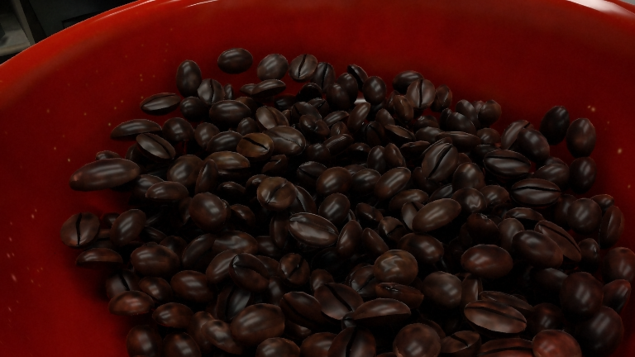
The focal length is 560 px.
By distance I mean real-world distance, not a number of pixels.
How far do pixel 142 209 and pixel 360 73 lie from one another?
0.075m

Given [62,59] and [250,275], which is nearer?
[250,275]

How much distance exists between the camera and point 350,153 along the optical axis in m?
0.162

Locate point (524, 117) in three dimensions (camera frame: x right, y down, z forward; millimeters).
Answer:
(59, -17, 161)

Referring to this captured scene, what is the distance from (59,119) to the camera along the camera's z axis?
13.7 centimetres

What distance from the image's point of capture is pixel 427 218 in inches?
4.74

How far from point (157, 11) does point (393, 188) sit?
0.272ft

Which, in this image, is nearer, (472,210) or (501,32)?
(472,210)

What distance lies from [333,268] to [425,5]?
8.7 cm

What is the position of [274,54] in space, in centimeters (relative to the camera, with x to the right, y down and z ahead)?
(-1.3, -3.7, 17.0)

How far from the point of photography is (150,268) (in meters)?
0.120

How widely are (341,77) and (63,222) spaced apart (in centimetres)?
8.8

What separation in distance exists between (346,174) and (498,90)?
0.057 metres

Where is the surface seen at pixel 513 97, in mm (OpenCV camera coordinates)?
(56, -24, 163)

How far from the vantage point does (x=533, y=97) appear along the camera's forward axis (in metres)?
0.158

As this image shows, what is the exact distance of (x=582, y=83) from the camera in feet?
0.478

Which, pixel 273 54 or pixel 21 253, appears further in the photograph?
pixel 273 54

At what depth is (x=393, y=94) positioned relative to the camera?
0.169 meters

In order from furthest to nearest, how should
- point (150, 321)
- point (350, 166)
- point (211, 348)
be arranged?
point (350, 166), point (150, 321), point (211, 348)

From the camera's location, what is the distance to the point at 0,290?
9.9 centimetres

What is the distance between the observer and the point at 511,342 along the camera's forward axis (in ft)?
0.318

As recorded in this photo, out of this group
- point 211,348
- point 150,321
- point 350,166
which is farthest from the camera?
point 350,166

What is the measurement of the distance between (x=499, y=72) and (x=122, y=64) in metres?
0.107
